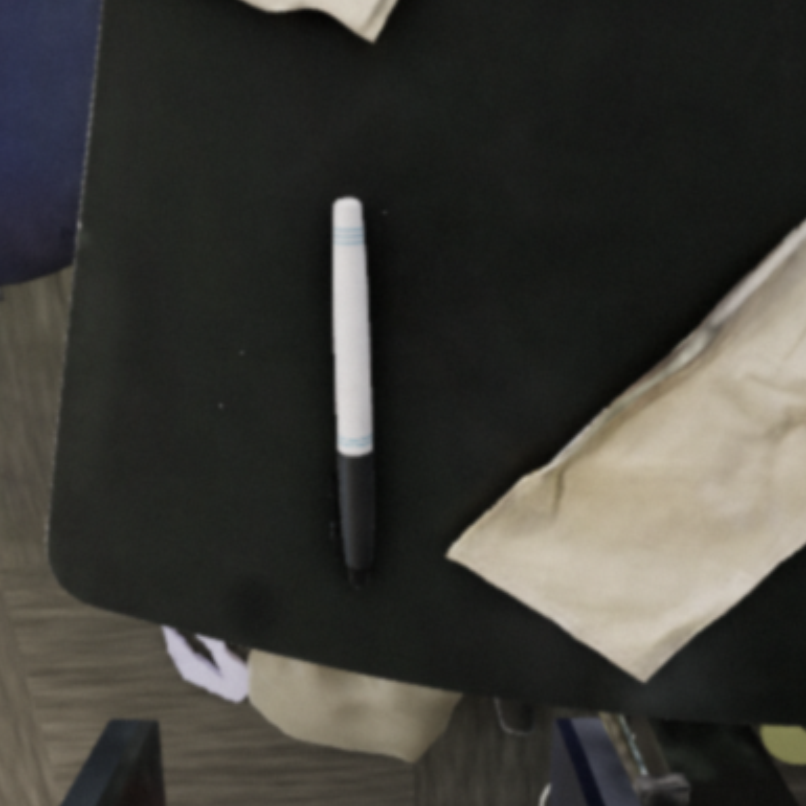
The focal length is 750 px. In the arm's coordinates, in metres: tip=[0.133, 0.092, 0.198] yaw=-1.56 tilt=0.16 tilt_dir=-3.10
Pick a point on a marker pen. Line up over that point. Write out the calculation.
Marker pen: pixel (352, 315)
Where the gripper would land: (374, 427)
Offset right in the image ~ -0.007 m
Offset up in the image ~ 0.044 m
Image right, in the arm's axes = (cos(yaw), sin(yaw)) = (cos(-1.56), sin(-1.56)) = (0.011, -1.000)
Image up, in the arm's axes = (-sin(yaw), cos(yaw)) = (1.000, 0.011)
Move = offset right * image right + offset up * image up = -0.007 * (0.011, -1.000) + 0.044 * (1.000, 0.011) = (0.044, 0.007) m
Target = tip + move = (0.133, 0.092) + (0.044, 0.007) = (0.177, 0.099) m
Length of the move = sqrt(0.044**2 + 0.007**2) = 0.045 m
Already lined up (within 0.02 m)? 0.045 >= 0.02, so no
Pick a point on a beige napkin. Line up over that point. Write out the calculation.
Beige napkin: pixel (647, 536)
Where the gripper would land: (374, 427)
Offset right in the image ~ 0.103 m
Offset up in the image ~ -0.044 m
Image right, in the arm's axes = (cos(yaw), sin(yaw)) = (cos(-1.56), sin(-1.56)) = (0.011, -1.000)
Image up, in the arm's axes = (-sin(yaw), cos(yaw)) = (1.000, 0.011)
Move = offset right * image right + offset up * image up = 0.103 * (0.011, -1.000) + (-0.044) * (1.000, 0.011) = (-0.043, -0.103) m
Target = tip + move = (0.133, 0.092) + (-0.043, -0.103) = (0.090, -0.011) m
Length of the move = sqrt((-0.043)**2 + (-0.103)**2) = 0.112 m
Already lined up (within 0.02 m)? 0.112 >= 0.02, so no
